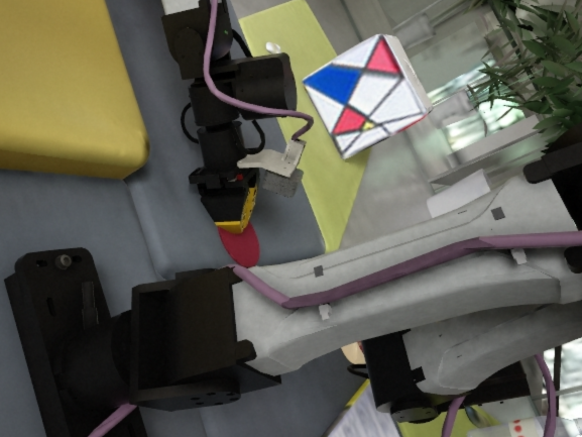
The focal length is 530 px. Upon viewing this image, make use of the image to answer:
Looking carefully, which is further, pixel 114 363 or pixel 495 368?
pixel 495 368

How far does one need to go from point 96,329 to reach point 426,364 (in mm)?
253

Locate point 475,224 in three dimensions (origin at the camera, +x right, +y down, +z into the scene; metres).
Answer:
(0.098, 0.003, 0.299)

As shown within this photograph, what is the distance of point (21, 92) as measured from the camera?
0.43m

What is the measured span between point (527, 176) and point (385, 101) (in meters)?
0.93

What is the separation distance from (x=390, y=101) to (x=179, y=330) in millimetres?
945

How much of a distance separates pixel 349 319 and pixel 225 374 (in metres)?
0.09

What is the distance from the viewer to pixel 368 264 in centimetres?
31.5

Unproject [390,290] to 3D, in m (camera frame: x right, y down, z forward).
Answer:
(0.054, 0.040, 0.305)

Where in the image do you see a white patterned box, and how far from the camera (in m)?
(359, 104), 1.210 m

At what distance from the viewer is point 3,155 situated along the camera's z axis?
1.377 ft

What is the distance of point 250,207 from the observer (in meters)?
0.71

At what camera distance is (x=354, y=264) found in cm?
31.9

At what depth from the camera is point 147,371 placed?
35.0cm

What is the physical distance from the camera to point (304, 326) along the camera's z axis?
0.32 metres

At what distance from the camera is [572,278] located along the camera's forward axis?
277mm

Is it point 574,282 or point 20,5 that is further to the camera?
point 20,5

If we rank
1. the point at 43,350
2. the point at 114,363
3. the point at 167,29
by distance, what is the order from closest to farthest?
1. the point at 114,363
2. the point at 43,350
3. the point at 167,29

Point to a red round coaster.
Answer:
[243,250]
